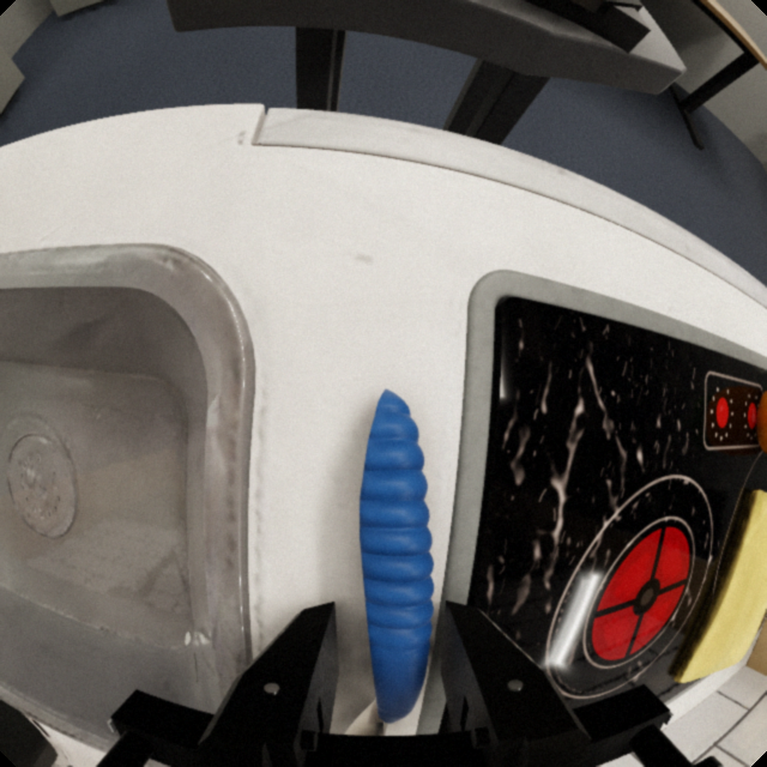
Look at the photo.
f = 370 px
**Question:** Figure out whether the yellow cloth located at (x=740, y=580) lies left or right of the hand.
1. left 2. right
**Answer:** 2

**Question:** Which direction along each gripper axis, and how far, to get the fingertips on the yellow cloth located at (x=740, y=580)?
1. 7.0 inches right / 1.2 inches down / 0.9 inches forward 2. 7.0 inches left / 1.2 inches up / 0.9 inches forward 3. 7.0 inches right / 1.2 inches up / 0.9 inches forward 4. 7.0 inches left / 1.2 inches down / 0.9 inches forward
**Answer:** 1

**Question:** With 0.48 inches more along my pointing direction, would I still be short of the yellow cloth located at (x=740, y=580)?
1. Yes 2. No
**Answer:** 1

